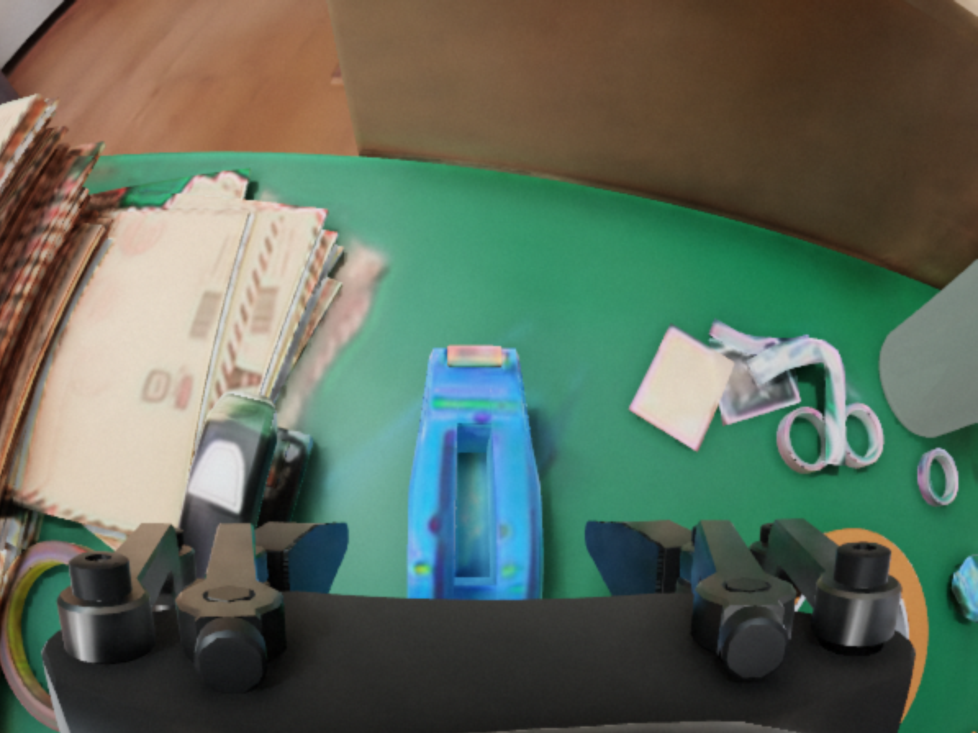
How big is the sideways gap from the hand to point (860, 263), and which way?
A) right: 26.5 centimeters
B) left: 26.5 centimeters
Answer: A)
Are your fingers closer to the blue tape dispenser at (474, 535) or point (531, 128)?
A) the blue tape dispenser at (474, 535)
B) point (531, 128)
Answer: A)
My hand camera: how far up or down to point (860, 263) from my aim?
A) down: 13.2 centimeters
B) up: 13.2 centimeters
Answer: B)
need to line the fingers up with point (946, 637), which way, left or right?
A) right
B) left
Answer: A)
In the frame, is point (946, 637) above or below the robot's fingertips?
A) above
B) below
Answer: B)
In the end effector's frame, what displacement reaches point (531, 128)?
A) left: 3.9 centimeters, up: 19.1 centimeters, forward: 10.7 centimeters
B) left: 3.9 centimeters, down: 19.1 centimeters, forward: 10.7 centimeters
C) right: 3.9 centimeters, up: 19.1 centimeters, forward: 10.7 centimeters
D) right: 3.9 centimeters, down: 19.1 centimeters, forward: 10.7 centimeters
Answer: C)
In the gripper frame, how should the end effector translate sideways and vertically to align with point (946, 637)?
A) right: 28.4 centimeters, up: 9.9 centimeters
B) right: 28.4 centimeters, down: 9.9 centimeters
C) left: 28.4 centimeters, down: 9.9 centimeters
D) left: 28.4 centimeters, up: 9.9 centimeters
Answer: B)
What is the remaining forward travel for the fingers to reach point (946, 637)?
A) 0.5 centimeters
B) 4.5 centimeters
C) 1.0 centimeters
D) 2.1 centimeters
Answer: B)
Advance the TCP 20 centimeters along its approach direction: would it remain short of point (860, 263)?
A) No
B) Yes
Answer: A)
